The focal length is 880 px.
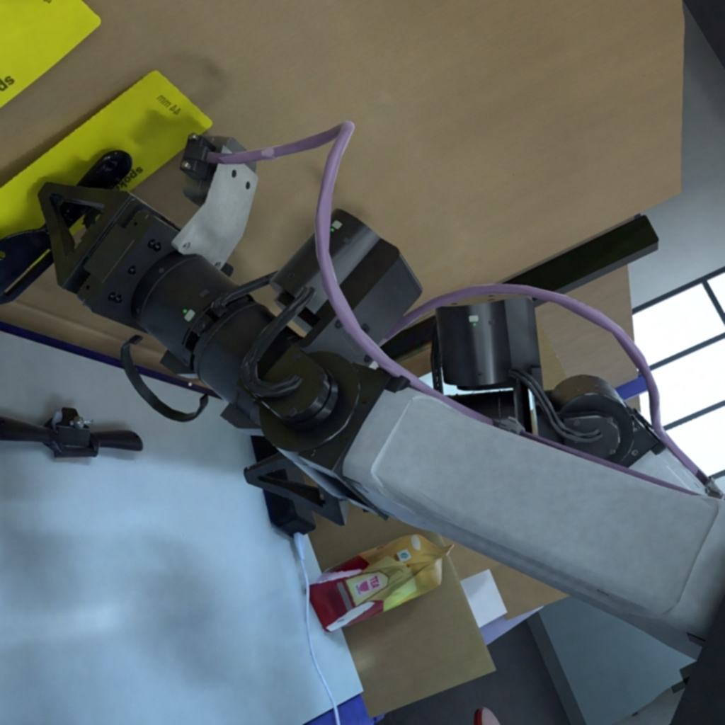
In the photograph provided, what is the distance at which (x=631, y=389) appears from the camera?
2.176 meters

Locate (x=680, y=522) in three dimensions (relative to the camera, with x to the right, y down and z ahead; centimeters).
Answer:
(12.3, 6.2, 33.9)

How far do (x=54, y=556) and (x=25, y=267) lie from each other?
21.9 centimetres

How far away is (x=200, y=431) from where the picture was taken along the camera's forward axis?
980mm

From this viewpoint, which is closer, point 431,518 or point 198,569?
point 431,518

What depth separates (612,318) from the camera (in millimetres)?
1517

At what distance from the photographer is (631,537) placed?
346mm

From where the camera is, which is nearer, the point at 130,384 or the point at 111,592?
the point at 111,592

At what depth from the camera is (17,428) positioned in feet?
2.127

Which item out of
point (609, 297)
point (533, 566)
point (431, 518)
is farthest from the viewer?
point (609, 297)

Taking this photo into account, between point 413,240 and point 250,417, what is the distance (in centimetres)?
45.8

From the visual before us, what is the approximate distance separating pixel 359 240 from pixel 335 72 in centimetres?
16.6

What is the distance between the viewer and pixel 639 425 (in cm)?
60.7

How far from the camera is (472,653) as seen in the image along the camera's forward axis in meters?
1.056

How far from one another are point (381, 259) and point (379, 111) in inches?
8.62

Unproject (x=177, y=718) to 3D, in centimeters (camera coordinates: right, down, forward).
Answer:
(-14.8, 28.4, 70.1)

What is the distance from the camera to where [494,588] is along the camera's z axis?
84.70 inches

